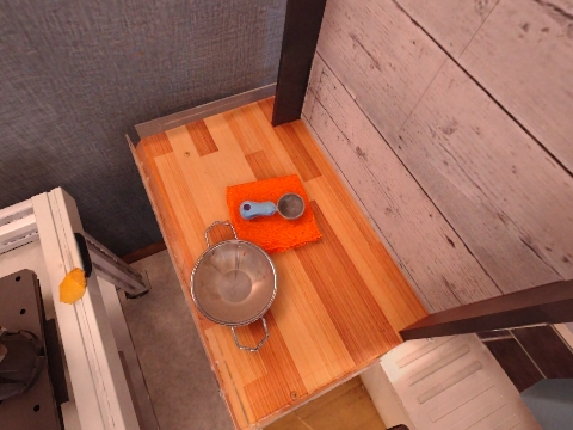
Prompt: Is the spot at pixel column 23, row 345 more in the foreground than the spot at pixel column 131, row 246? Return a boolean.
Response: true

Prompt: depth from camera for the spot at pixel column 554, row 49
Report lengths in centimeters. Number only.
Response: 18.2

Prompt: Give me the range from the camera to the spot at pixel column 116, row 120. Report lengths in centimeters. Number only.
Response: 48.7

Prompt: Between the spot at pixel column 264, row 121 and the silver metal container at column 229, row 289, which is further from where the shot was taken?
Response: spot at pixel column 264, row 121

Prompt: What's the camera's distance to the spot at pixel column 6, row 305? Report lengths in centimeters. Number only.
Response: 31.3

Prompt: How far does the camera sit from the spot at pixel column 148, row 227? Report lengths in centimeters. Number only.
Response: 78.4

